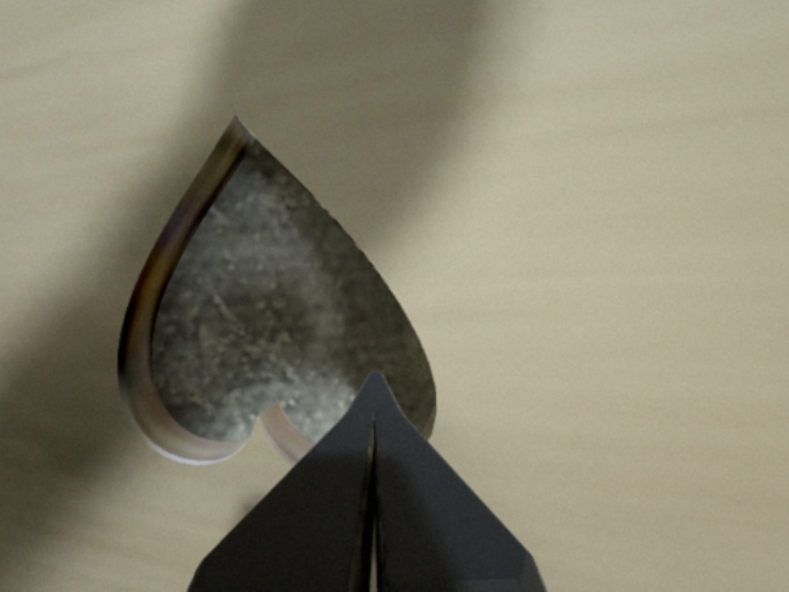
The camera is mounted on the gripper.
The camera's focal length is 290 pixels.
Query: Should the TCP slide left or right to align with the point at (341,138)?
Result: left
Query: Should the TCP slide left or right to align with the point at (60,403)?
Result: left
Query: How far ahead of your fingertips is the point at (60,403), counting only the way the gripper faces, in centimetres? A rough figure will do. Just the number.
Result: 2
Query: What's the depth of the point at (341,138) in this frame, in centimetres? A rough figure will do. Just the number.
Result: 9
